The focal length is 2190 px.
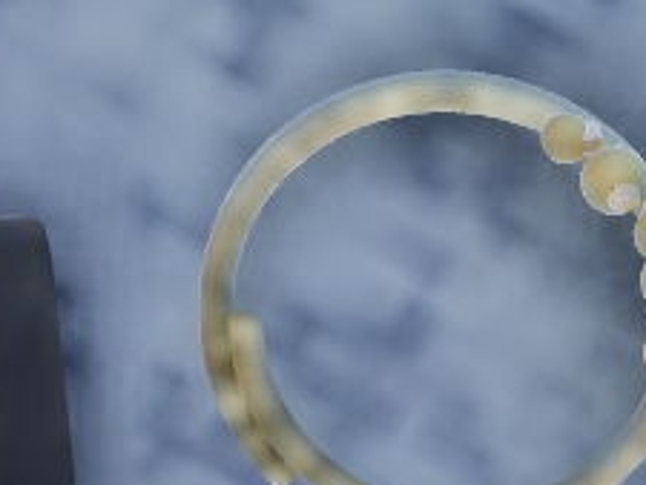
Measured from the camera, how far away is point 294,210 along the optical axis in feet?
0.31

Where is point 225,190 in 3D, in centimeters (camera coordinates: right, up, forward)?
(-0.4, 0.2, 9.6)

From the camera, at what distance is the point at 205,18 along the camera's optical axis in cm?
9.3

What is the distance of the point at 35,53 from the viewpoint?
94 mm

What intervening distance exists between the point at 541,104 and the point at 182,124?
0.01m

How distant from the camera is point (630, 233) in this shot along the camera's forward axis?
0.312 ft

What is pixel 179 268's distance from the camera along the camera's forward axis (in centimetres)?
9.7

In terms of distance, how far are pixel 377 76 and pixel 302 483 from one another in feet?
0.06

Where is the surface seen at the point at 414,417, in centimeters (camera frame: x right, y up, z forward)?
(0.4, -0.8, 9.8)

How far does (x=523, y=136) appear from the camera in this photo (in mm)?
94

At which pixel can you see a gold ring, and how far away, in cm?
[242,403], 9.8 cm

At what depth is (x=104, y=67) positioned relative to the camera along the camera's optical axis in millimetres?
94

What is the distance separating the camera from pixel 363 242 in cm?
9.6
